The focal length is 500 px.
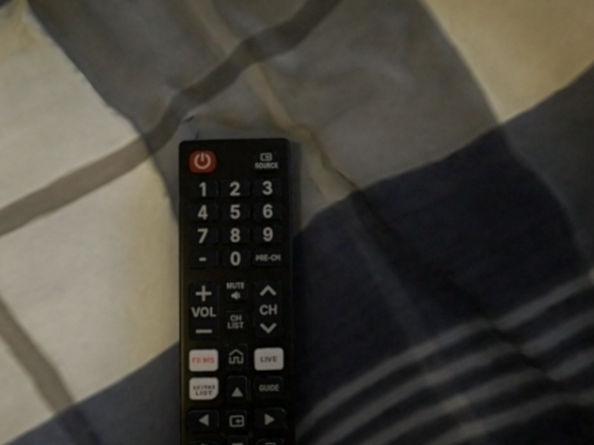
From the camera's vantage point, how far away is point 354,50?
0.191 meters

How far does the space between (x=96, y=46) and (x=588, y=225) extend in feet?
0.626

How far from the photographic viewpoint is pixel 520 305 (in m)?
0.168

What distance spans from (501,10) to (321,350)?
132mm

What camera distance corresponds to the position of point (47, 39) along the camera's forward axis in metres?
0.197

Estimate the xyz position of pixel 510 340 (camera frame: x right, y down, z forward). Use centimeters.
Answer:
(7.1, 4.0, 16.9)

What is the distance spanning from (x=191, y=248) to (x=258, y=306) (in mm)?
33

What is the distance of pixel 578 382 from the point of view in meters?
0.160

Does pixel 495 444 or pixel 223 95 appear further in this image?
pixel 223 95

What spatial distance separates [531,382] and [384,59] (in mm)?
124

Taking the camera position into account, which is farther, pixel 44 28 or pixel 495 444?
pixel 44 28

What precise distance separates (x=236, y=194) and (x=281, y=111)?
0.040 metres

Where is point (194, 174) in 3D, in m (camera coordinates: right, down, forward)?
(-0.038, -0.018, 0.184)

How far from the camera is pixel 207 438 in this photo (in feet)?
0.560

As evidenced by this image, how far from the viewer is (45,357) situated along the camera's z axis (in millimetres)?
196

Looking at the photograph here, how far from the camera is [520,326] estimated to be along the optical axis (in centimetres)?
16.7

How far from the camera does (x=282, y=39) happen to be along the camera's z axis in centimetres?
19.9

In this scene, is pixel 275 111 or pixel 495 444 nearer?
pixel 495 444

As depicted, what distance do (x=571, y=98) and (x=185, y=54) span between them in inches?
5.55

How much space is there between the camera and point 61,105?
0.200 m

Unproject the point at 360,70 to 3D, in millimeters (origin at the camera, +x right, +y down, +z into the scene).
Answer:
(23, -56, 190)
